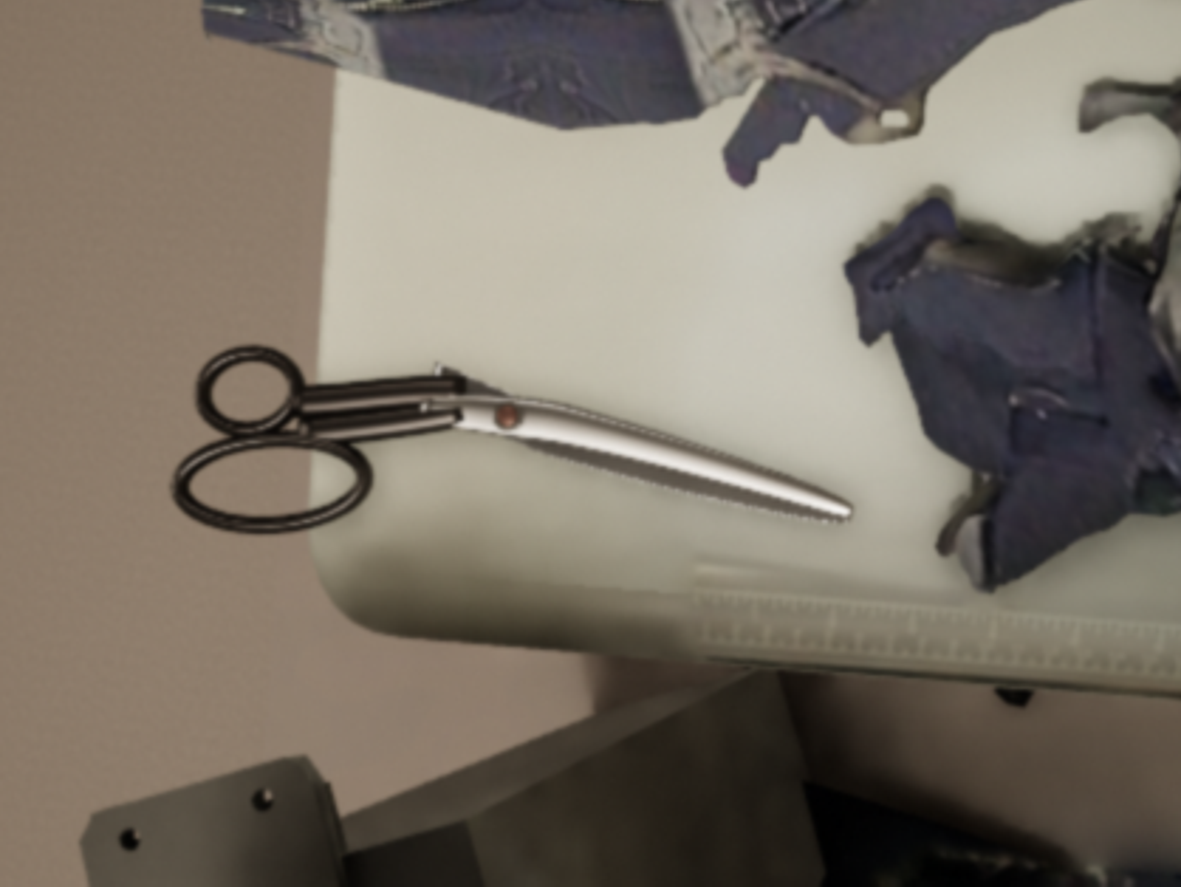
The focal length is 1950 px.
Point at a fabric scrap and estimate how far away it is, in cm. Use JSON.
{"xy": [902, 272], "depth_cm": 59.8}
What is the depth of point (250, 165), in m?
1.53
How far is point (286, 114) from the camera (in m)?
1.53
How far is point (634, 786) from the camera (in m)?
0.77
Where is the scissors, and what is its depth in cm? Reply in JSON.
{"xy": [394, 408], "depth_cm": 64.6}
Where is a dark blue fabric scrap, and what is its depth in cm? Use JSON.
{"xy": [1052, 453], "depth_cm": 58.1}
